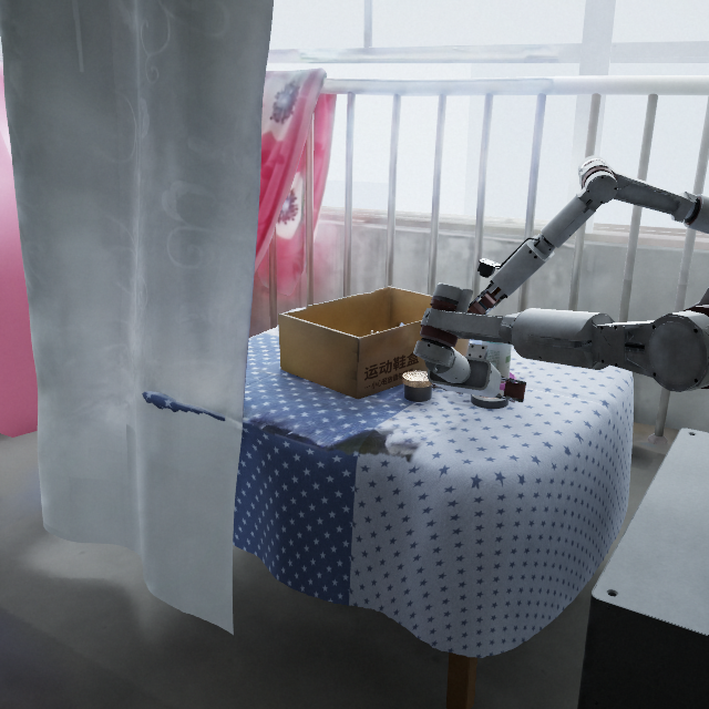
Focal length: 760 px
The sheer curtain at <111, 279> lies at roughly 141 cm from the camera.
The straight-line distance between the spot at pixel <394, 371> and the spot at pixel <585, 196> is 42 cm.
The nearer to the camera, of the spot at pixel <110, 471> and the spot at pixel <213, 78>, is the spot at pixel <213, 78>.
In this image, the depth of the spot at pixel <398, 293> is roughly 153 cm.
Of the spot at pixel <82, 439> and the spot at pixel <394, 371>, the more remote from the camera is the spot at pixel <82, 439>.
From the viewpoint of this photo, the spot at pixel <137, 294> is 130 cm away.
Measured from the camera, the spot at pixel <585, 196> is 114 cm away.
